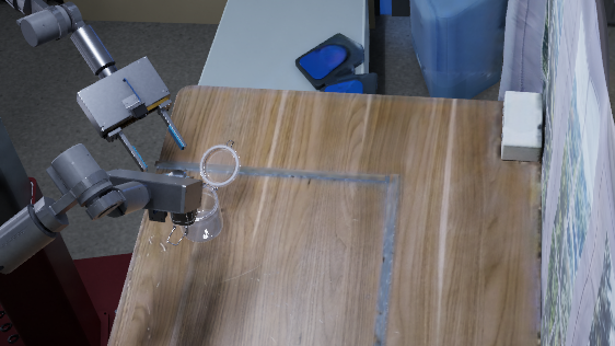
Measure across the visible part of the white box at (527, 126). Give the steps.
Physical size ~ 7.5 cm
Edges: (502, 125), (542, 127)
Size in pixels = sqrt((542 - 502)**2 + (127 - 125)**2) = 40 px
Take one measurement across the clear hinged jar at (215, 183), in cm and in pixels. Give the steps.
Physical size ~ 19.6 cm
Edges: (191, 240), (233, 141)
Size in pixels = sqrt((233 - 191)**2 + (240 - 141)**2) = 108 px
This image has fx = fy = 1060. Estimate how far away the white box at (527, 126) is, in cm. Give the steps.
Depth = focal length * physical size / size in pixels = 1060 * 7.5 / 40 = 198.8 cm
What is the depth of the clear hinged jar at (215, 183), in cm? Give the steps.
Depth = focal length * physical size / size in pixels = 1060 * 19.6 / 108 = 192.4 cm
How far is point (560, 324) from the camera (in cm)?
147.3
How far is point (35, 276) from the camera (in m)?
2.114
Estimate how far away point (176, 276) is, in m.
1.905
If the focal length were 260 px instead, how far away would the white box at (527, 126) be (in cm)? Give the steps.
Depth = focal length * physical size / size in pixels = 260 * 7.5 / 40 = 48.8 cm
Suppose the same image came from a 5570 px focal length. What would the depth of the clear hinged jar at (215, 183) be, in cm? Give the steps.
Depth = focal length * physical size / size in pixels = 5570 * 19.6 / 108 = 1010.9 cm
